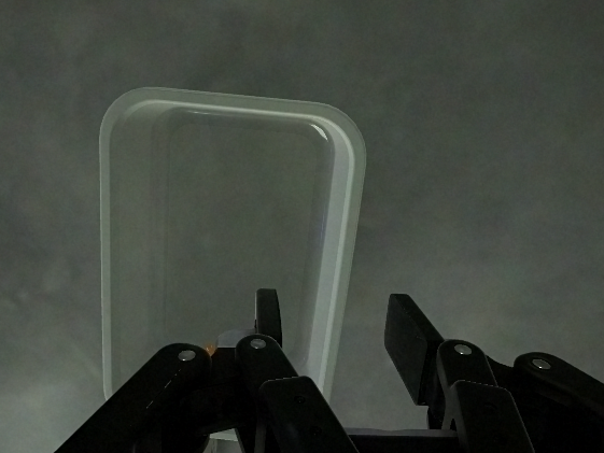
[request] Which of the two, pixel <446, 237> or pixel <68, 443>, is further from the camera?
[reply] pixel <446, 237>
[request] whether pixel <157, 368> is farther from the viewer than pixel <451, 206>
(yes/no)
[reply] No
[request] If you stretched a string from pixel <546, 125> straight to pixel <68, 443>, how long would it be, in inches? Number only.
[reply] 8.9
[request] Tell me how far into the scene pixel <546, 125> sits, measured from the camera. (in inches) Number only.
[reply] 8.6
